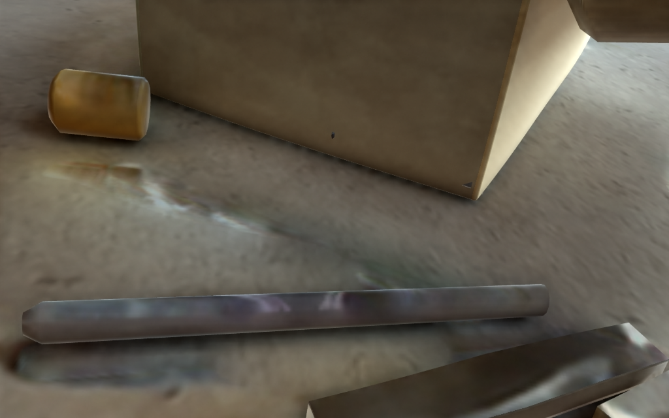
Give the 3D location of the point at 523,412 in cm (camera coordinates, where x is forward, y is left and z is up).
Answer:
(21.1, -5.3, -5.7)

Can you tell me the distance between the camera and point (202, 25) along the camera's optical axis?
33.9cm

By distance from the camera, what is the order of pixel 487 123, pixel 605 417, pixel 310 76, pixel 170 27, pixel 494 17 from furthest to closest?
pixel 170 27 > pixel 310 76 > pixel 487 123 > pixel 494 17 > pixel 605 417

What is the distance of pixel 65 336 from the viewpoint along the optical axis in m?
0.214

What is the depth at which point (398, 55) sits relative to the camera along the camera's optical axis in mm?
304

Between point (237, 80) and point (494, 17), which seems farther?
point (237, 80)

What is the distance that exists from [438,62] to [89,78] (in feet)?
0.473

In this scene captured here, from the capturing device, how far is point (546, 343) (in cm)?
23.5

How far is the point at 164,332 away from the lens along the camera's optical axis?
22.2 centimetres

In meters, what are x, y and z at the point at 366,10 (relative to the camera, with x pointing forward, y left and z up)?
(0.300, -0.013, 0.079)

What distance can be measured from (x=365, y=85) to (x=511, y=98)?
0.197 ft

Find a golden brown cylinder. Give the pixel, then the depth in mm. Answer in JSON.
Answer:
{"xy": [125, 106], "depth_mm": 314}

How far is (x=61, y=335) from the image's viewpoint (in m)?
0.214

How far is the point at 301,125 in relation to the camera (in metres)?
0.341

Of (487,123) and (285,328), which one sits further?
(487,123)

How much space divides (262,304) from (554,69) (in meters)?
0.223

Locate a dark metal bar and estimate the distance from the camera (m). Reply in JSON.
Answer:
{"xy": [37, 322], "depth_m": 0.211}

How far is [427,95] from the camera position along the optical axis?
1.008 ft

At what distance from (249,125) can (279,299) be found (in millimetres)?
143
